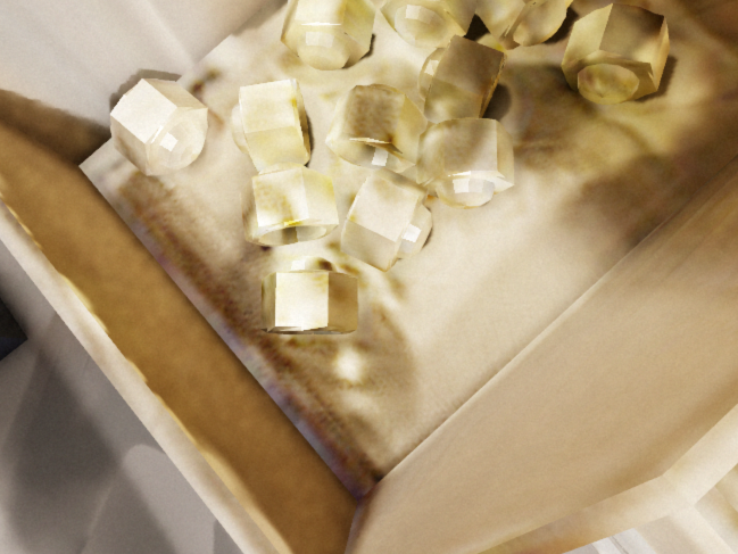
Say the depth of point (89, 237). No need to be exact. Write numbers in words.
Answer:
five inches
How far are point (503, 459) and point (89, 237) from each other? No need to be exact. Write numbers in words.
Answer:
four inches
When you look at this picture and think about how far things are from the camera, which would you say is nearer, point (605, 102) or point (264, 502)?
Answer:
point (264, 502)
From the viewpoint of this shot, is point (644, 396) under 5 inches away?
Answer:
yes
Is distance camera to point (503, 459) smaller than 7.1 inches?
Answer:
yes
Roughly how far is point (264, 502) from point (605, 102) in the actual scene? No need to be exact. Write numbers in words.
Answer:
five inches
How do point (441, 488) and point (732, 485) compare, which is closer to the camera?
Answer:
point (441, 488)
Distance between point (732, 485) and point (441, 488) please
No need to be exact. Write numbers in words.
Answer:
four inches
